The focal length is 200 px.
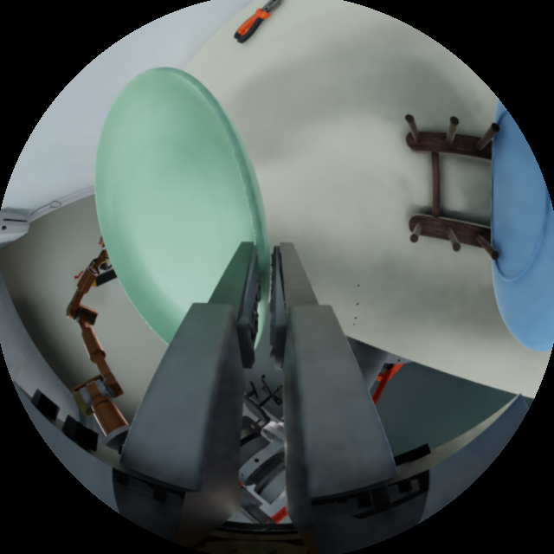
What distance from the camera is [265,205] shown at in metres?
0.37

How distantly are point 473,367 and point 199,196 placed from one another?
0.41 m

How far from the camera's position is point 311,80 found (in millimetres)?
191

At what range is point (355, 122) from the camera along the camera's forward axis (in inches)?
7.53

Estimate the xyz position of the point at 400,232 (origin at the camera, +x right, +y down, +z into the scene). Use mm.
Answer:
(162, -58, 218)

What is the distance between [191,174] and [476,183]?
277mm

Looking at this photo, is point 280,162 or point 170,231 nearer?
point 170,231

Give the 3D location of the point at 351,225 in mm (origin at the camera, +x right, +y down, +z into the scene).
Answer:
(109, -75, 265)

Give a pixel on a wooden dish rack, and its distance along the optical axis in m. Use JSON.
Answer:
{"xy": [472, 234], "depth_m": 0.135}

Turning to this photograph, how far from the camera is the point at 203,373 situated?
2.0 cm

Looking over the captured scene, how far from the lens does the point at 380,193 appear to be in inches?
8.51

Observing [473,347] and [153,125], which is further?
[473,347]

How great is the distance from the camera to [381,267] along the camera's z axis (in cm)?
25.6

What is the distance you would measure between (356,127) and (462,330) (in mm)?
320

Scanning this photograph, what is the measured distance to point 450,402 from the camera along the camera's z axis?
0.80 m

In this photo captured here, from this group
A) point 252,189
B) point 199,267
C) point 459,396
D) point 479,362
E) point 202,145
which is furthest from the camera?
point 459,396

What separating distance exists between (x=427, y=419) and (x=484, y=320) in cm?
167.7

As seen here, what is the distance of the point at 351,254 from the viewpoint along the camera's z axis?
0.28m
